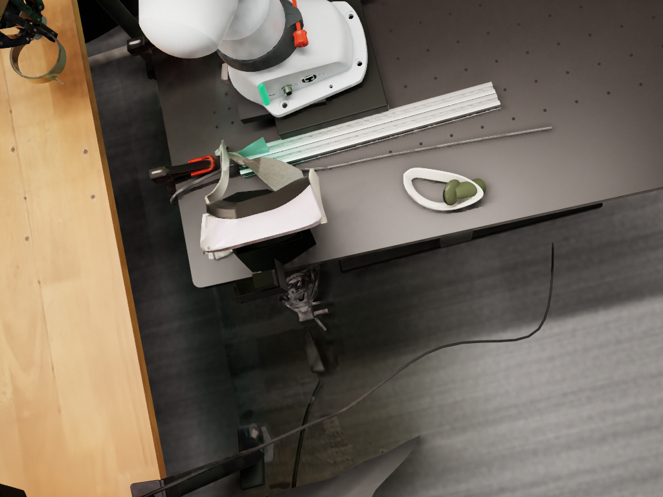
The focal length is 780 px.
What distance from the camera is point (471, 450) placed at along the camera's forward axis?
6.453 feet

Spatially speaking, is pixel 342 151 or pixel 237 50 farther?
pixel 342 151

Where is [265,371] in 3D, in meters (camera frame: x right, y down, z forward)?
(-0.177, 0.328, 2.078)

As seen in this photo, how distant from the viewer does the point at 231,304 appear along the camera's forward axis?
6.960ft

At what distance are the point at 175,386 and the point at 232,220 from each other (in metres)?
1.128

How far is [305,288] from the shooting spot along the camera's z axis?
2.022m

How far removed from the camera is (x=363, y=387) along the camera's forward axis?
203.2cm

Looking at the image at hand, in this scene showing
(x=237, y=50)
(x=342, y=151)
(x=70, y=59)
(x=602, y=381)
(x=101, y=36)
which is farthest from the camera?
(x=101, y=36)

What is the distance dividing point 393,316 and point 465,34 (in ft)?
3.102

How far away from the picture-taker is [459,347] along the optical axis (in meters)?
2.013

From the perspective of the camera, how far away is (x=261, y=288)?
118.1 centimetres

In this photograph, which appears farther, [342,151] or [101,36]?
[101,36]

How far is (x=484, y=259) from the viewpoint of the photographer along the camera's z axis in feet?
6.690

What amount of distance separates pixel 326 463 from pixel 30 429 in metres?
0.937

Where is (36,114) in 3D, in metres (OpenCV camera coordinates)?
(-0.506, -0.229, 1.339)

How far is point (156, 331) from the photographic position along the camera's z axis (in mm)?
2141

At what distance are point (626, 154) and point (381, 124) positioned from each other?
380mm
